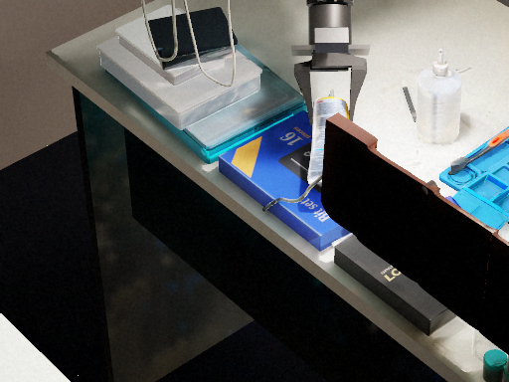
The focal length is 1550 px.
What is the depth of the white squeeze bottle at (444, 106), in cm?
204.3
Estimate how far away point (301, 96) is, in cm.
215.2
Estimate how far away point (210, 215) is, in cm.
232.0
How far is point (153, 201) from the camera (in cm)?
245.2
